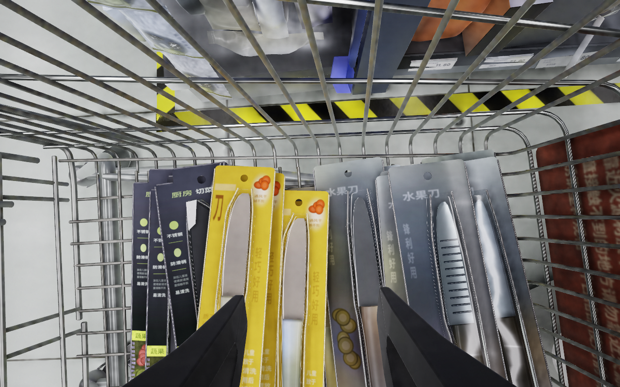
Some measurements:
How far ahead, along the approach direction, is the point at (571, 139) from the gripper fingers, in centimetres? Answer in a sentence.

The fingertips would draw even with the point at (571, 139) after a forward move of 19.8 cm.

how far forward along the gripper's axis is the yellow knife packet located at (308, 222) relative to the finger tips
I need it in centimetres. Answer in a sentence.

To be level with the yellow knife packet located at (308, 222), the gripper must still advance 21.8 cm.

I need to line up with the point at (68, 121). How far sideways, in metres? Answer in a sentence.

Taken left-right from the claw, the point at (68, 121) is located 0.245 m to the left.

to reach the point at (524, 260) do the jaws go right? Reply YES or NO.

YES

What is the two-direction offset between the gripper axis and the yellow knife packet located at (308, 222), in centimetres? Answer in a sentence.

The alignment correction needed for the yellow knife packet located at (308, 222) in the end effector's frame is 0.5 cm to the left and 9.6 cm down.

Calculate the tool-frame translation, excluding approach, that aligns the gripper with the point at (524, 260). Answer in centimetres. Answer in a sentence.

To line the gripper up with the point at (524, 260) in its own frame, it should move 21.5 cm to the right and 12.5 cm down.

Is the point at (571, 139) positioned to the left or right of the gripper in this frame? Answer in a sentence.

With the gripper as reference, the point at (571, 139) sits to the right.

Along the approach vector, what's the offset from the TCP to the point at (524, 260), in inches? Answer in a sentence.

The along-axis distance from the fingertips to the point at (524, 260) works out to 7.7 in.

